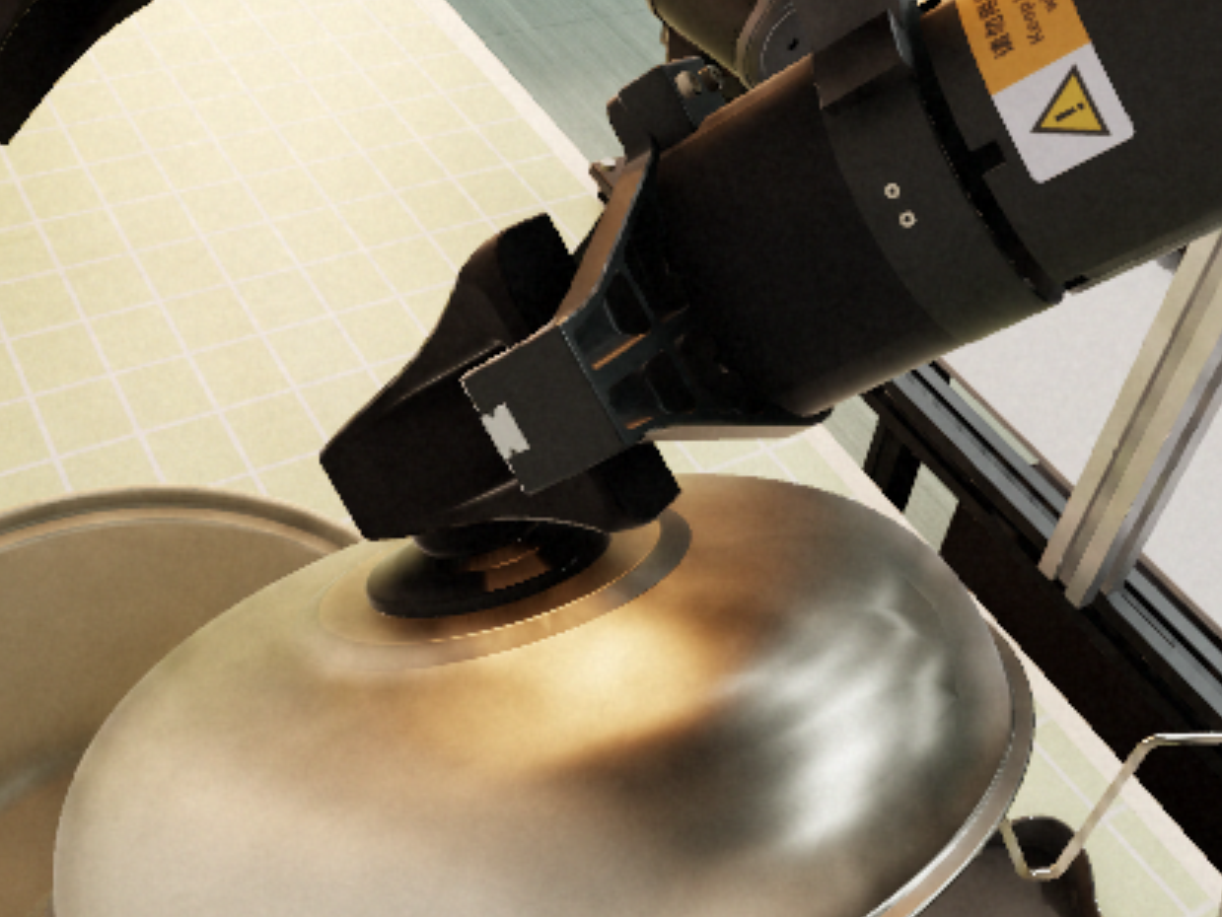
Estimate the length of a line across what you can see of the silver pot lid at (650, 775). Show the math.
Actual size ≈ 18.8 cm
Edges: (48, 906), (1031, 693)
Size in the image = sqrt((1031 - 48)^2 + (906 - 693)^2) = 1006 px
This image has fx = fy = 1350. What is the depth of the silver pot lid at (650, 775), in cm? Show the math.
Depth = focal length * actual size / size in the image = 1350 * 18.8 / 1006 = 25.2 cm
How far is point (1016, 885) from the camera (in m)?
0.524
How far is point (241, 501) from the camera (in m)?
0.465
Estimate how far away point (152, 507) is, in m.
0.466
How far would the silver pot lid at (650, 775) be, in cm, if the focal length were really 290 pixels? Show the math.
Depth = focal length * actual size / size in the image = 290 * 18.8 / 1006 = 5.4 cm
